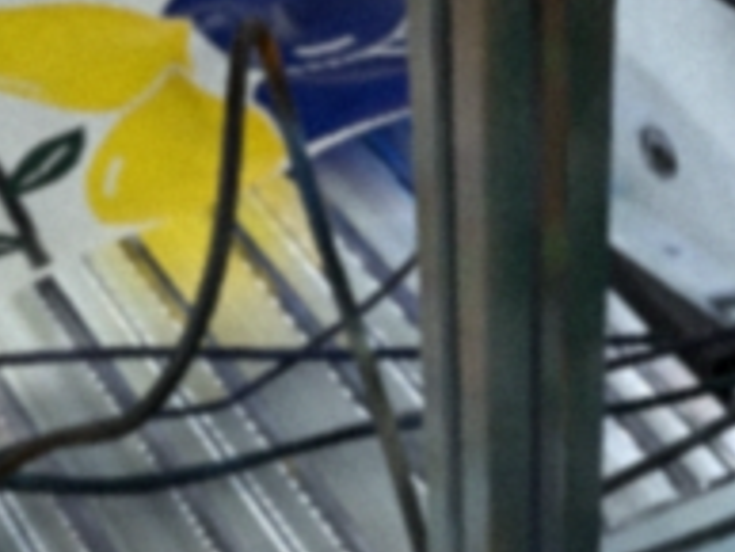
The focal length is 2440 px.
**What's the camera's distance to the surface at (1, 47)?
A) 45 in B) 13 in C) 24 in**
A

**Measure the surface at (458, 146) to the surface at (32, 142), straight line.
A) 25 in B) 38 in C) 56 in D) 17 in**
A

**Tell me: the surface at (306, 20) or the surface at (458, 146), which is nearer the camera?
A) the surface at (306, 20) B) the surface at (458, 146)**
B

